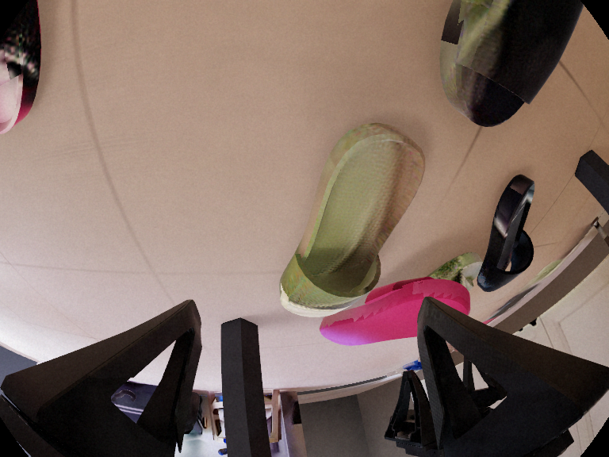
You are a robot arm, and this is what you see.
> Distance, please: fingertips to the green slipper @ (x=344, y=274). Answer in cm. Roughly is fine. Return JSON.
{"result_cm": 17}
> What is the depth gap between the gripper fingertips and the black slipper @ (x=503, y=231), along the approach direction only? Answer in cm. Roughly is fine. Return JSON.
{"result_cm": 12}
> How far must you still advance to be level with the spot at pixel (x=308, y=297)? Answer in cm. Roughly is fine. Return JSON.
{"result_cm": 10}
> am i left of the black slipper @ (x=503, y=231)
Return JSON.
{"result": true}
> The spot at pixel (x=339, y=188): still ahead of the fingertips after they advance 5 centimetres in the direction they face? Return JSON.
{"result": true}
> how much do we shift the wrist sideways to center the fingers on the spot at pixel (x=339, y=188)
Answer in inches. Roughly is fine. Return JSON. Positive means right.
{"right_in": 1}
